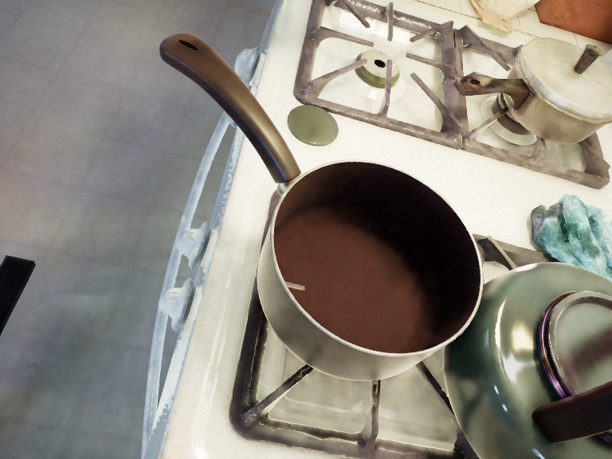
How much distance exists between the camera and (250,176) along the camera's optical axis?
55.2 cm

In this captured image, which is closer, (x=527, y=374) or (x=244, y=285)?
(x=527, y=374)

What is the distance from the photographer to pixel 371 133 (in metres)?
0.642

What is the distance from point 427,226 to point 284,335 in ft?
0.593

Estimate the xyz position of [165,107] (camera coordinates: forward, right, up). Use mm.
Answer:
(1789, -506, 440)

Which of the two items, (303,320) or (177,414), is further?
(177,414)

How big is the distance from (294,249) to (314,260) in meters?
0.022

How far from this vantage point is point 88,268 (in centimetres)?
140.8

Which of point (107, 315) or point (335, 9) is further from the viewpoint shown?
point (107, 315)

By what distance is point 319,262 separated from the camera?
1.597ft

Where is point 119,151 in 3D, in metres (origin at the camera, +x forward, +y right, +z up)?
(1.642, -0.615, 0.257)

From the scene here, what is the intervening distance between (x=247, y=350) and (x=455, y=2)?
71.4 centimetres

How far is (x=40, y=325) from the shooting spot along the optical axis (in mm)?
1297

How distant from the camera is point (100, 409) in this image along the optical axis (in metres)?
1.225

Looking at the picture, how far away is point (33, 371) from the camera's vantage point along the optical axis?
1.236 metres

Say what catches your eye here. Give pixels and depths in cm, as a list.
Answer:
- lidded pot (565,127): 65.0 cm
- burner grate (313,37): 70.2 cm
- blue-grey bar (205,169): 74.2 cm
- dark saucepan (399,257): 51.3 cm
- burner cap (311,118): 62.2 cm

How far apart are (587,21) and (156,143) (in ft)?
4.268

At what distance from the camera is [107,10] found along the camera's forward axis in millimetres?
1987
